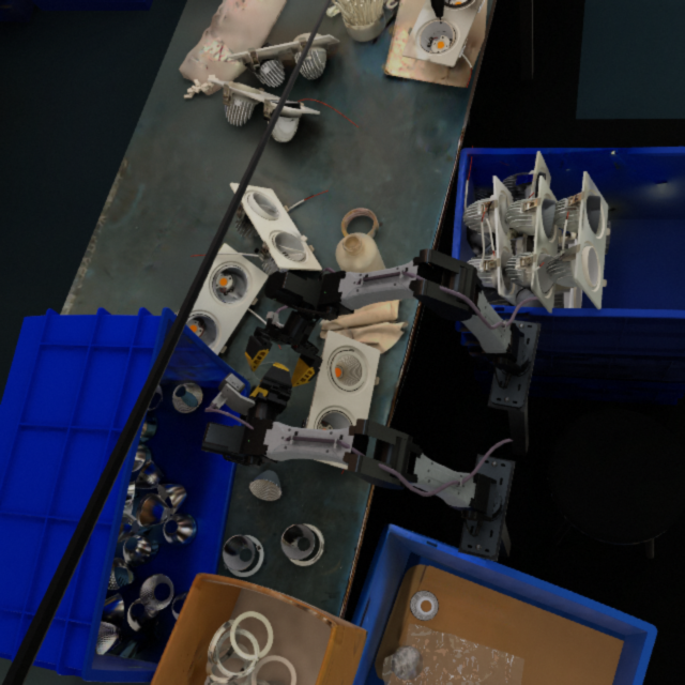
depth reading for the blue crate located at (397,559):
1.99 m
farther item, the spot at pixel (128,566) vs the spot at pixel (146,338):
the spot at pixel (128,566)
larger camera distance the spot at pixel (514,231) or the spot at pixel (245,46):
the spot at pixel (245,46)
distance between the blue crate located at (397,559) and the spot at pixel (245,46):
1.49 m
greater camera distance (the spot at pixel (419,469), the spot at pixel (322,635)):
the spot at pixel (322,635)
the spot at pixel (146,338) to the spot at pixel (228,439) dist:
0.24 m
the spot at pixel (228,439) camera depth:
1.43 m
